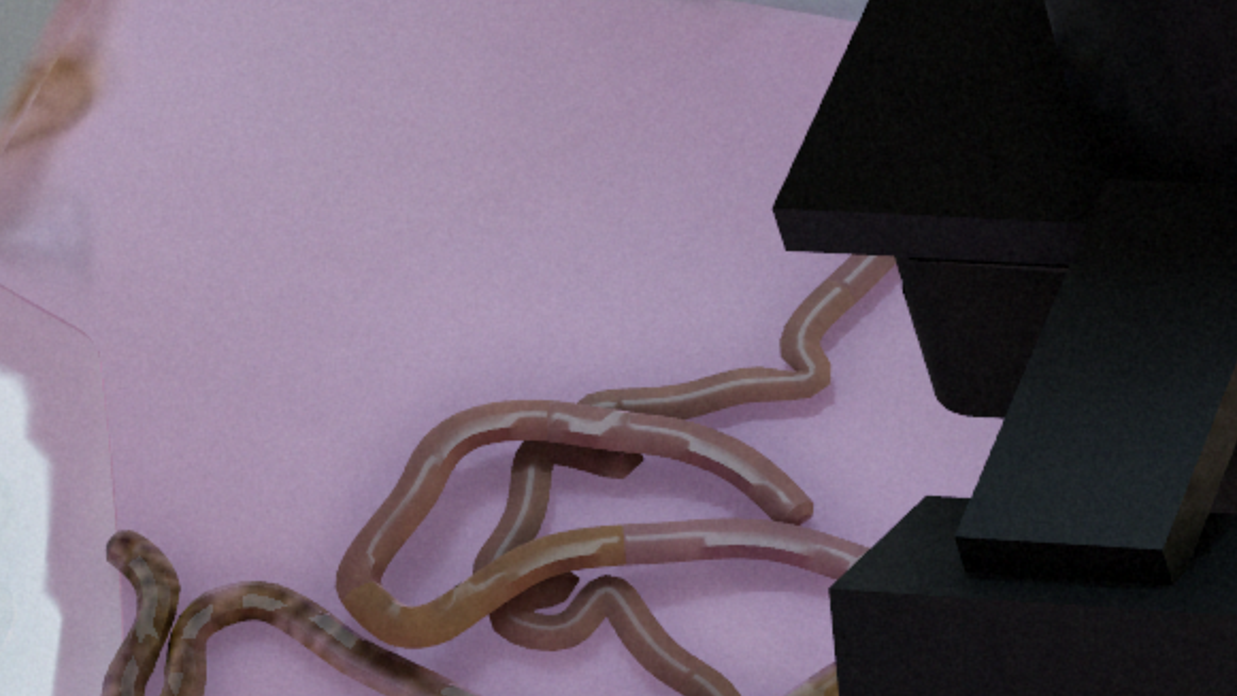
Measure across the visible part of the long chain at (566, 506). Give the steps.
Real span ≈ 5.5 cm
Edge pixels: (351, 543), (782, 470)
Span in the image = sqrt((782 - 351)^2 + (543 - 470)^2) = 437 px
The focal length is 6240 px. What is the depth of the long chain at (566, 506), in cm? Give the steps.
Depth = focal length * real span / span in the image = 6240 * 5.5 / 437 = 78.5 cm
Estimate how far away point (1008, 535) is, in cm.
56.1
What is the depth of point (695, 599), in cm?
78.6
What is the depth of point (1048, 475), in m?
0.56
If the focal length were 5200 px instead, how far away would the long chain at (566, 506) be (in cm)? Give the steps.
Depth = focal length * real span / span in the image = 5200 * 5.5 / 437 = 65.4 cm
